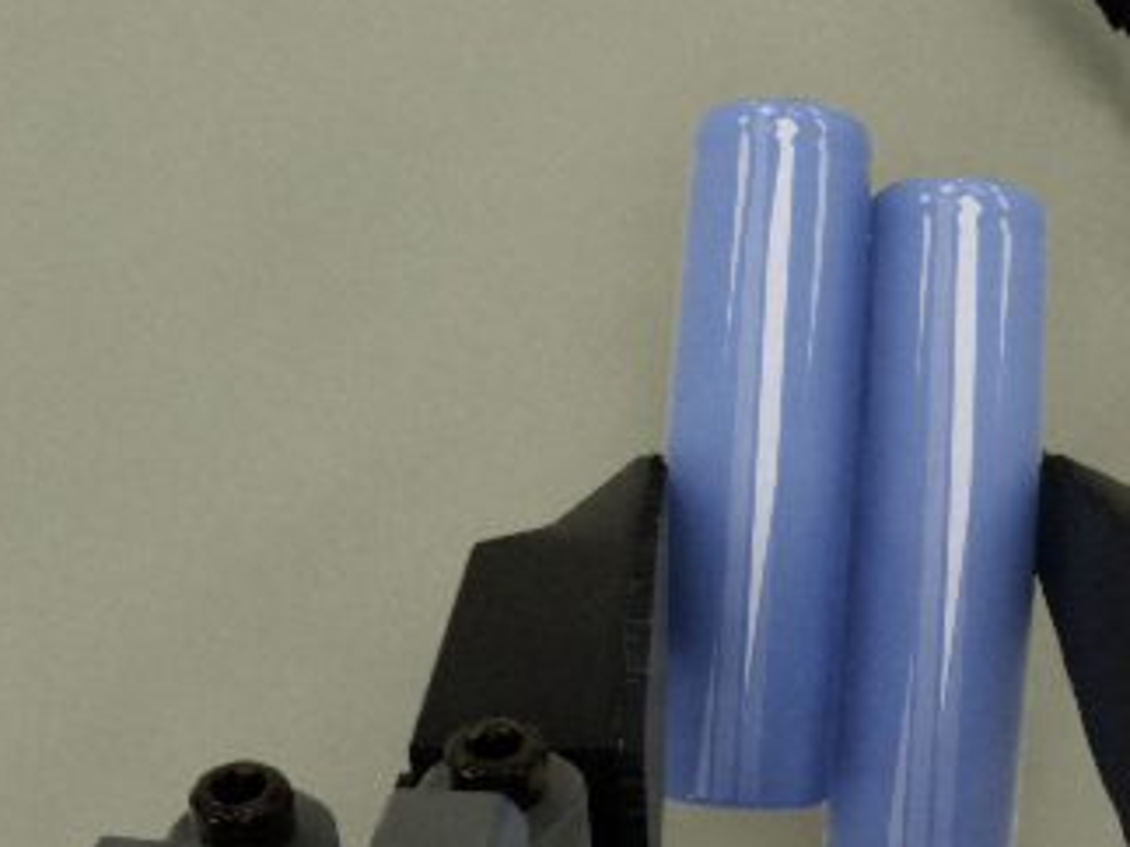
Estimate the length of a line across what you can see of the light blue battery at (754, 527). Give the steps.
Physical size ≈ 6.4 cm
Opposite edges: (736, 808), (782, 94)
Size in the image = √((782 − 736)² + (808 − 94)²) = 715 px
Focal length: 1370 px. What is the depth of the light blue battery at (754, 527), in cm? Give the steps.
Depth = focal length × physical size / size in the image = 1370 × 6.4 / 715 = 12.3 cm
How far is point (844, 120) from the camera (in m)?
0.126
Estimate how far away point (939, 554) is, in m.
0.119
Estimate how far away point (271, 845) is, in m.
0.062
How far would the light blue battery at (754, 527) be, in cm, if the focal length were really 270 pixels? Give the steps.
Depth = focal length × physical size / size in the image = 270 × 6.4 / 715 = 2.4 cm
